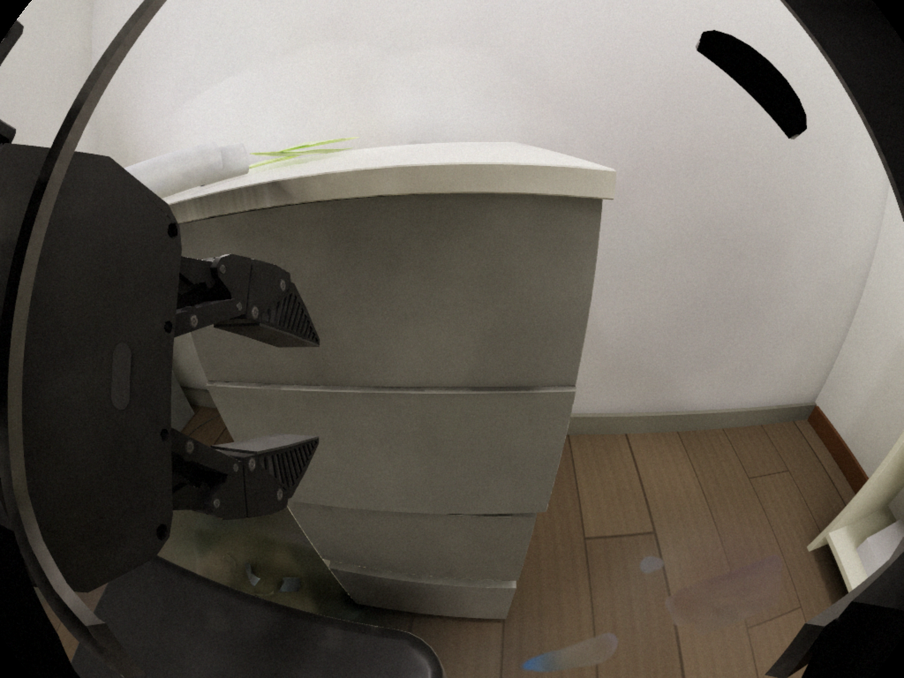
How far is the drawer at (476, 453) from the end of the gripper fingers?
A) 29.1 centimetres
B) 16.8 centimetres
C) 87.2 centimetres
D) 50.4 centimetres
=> B
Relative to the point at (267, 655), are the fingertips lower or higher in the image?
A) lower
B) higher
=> B
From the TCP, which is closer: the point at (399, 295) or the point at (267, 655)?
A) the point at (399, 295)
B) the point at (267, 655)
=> A
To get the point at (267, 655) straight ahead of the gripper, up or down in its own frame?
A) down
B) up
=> A
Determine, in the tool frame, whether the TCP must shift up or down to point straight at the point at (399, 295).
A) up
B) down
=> A
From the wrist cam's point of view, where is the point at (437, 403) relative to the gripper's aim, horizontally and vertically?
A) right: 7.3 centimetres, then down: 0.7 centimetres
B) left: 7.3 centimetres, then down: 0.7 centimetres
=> A
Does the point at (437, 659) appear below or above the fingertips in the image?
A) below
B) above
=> A
